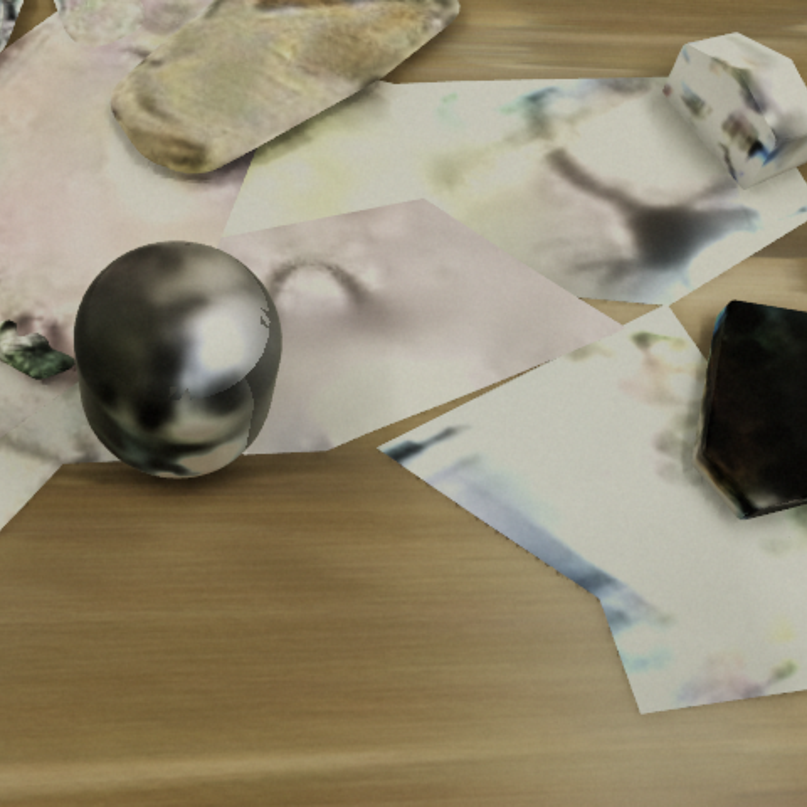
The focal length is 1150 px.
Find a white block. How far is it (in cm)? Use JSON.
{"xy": [745, 81], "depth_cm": 67.3}
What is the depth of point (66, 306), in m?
0.626
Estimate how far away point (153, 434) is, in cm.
51.7
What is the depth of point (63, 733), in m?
0.535
